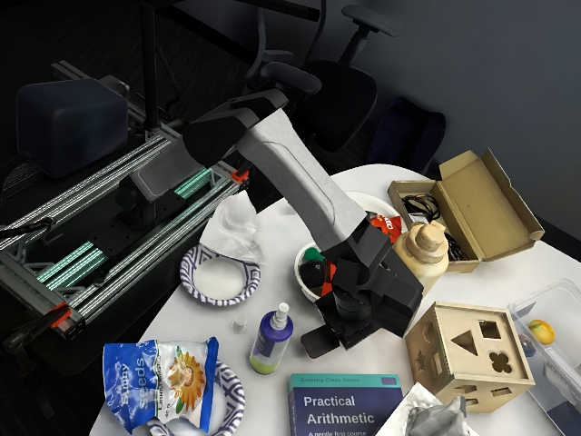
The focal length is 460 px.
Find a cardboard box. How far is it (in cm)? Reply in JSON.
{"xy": [497, 208], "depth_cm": 107.4}
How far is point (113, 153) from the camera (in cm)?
106.8
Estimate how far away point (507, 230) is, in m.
1.041
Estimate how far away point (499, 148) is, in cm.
226.9
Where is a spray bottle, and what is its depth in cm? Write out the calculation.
Pixel: (268, 340)
Edge pixels: (256, 338), (285, 348)
Size in pixels = √((285 − 256)² + (348 − 338)²) = 31 px
Real size ≈ 5.0 cm
Distance from the camera = focal length × real size ÷ size in pixels = 460 × 5.0 ÷ 31 = 74.2 cm
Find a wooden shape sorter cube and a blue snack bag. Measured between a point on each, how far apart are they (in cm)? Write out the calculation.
Wooden shape sorter cube: at (428, 356), depth ≈ 80.6 cm
Blue snack bag: at (167, 375), depth ≈ 68.7 cm
Gap in the image plane ≈ 42.4 cm
Depth gap = 80.6 − 68.7 = 11.9 cm
Total distance = √(gap in the image plane² + depth gap²) = √(42.4² + 11.9²) = 44.0 cm
